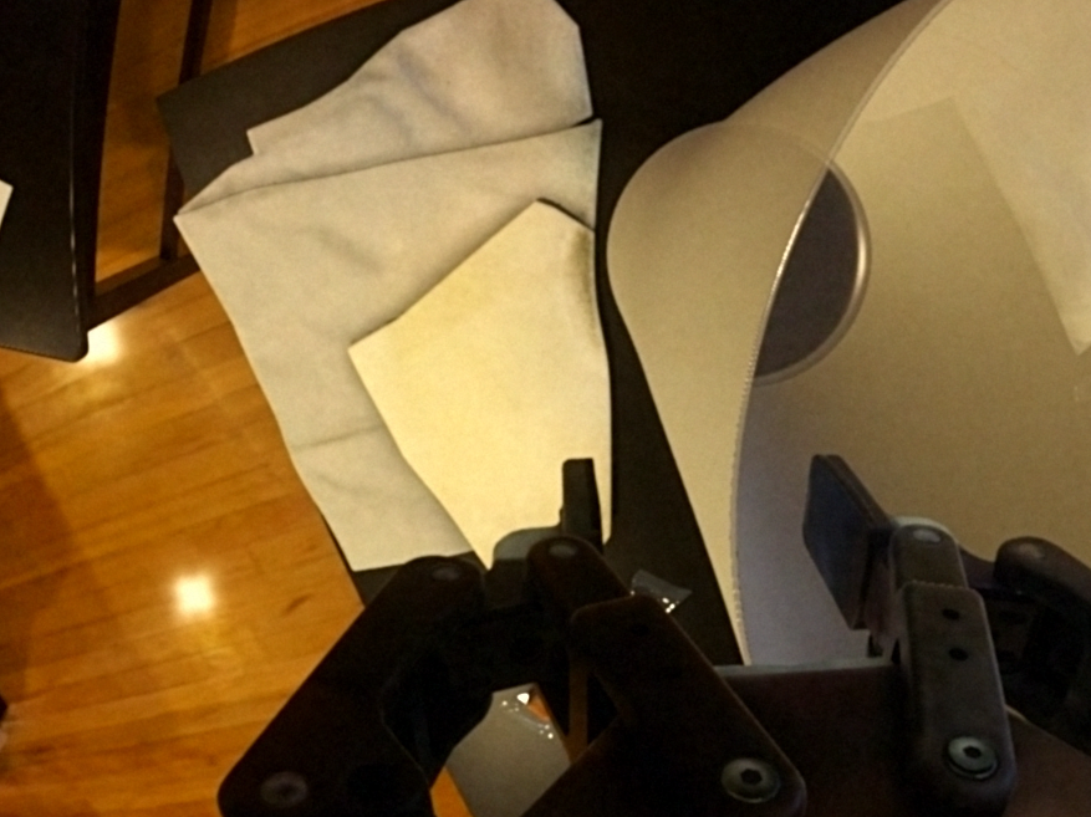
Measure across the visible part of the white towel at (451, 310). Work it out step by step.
True size ≈ 20.4 cm
Edges: (268, 400), (594, 241)
Size in the image = √((594 − 268)² + (400 − 241)²) = 363 px
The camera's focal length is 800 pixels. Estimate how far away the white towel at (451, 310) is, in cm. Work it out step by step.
Depth = focal length × true size / size in the image = 800 × 20.4 / 363 = 45.0 cm
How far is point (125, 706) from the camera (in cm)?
153.7
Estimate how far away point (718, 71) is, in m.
0.40
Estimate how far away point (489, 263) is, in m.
0.42
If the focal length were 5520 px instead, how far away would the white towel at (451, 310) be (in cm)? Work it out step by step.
Depth = focal length × true size / size in the image = 5520 × 20.4 / 363 = 310.2 cm
